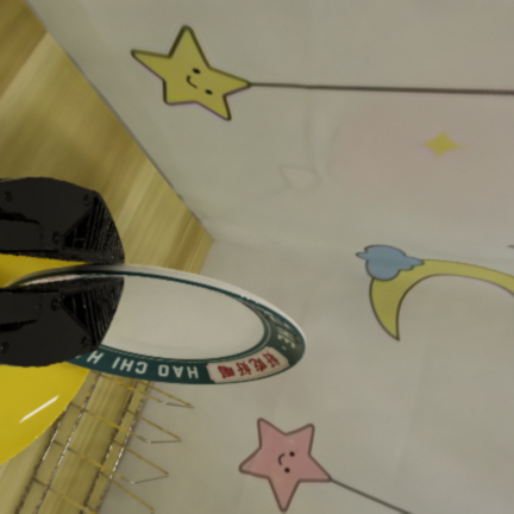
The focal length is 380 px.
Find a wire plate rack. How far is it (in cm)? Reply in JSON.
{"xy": [89, 392], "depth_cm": 37.9}
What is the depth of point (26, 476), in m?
0.358
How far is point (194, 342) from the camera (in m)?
0.294
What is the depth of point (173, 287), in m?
0.218
